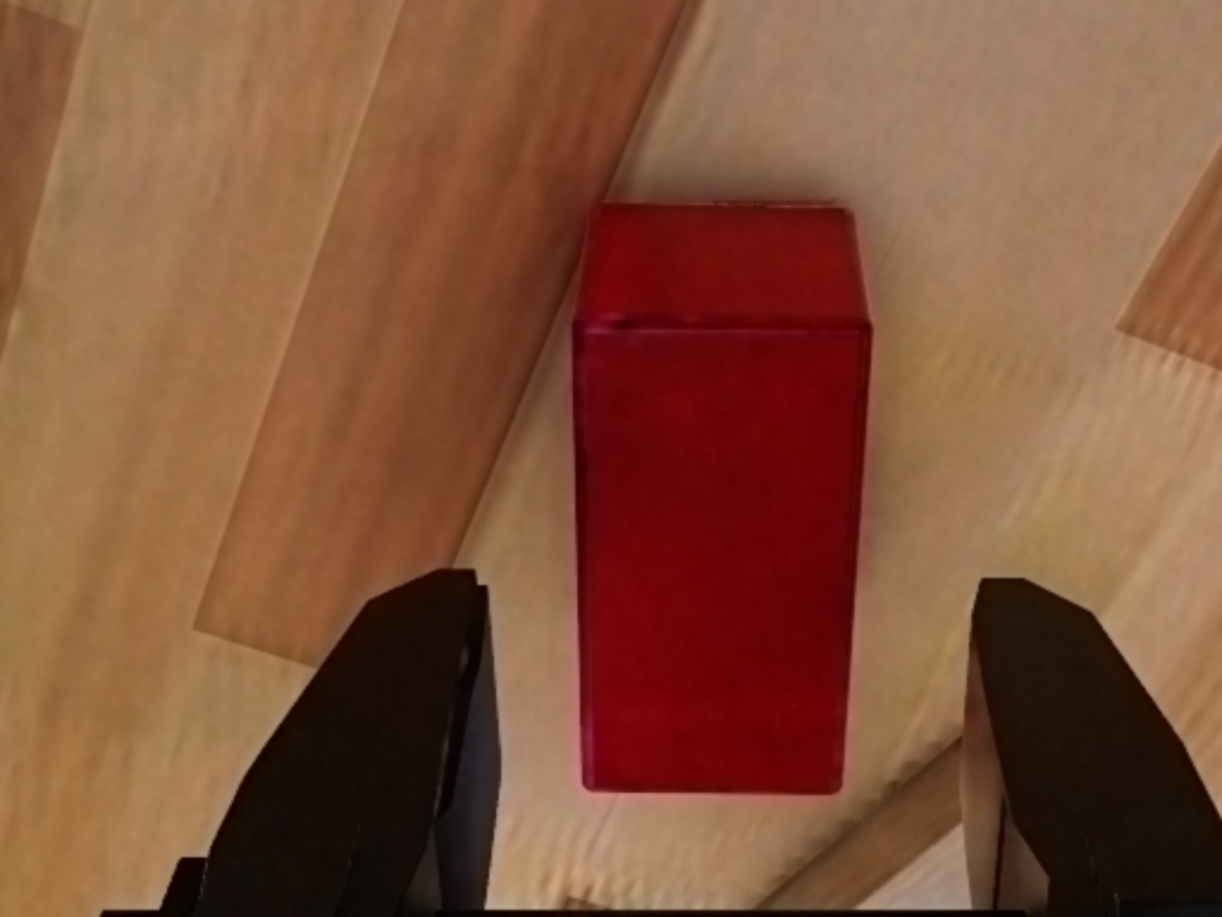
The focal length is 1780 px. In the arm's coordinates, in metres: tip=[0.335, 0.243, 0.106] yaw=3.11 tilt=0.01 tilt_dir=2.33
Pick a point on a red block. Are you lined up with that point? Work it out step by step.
Red block: at (757, 318)
Where the gripper would land: (729, 580)
Offset right in the image ≈ 0.003 m
Offset up in the image ≈ 0.030 m
Image right, in the arm's axes = (cos(yaw), sin(yaw)) = (cos(3.11), sin(3.11)) = (-1.000, 0.032)
Image up, in the arm's axes = (-sin(yaw), cos(yaw)) = (-0.032, -1.000)
Move = offset right * image right + offset up * image up = 0.003 * (-1.000, 0.032) + 0.030 * (-0.032, -1.000) = (-0.004, -0.030) m
New position = tip + move = (0.335, 0.243) + (-0.004, -0.030) = (0.331, 0.213) m
Distance to move = sqrt((-0.004)^2 + (-0.030)^2) = 0.030 m
Lined up (within 0.02 m)? 0.030 >= 0.02, so no
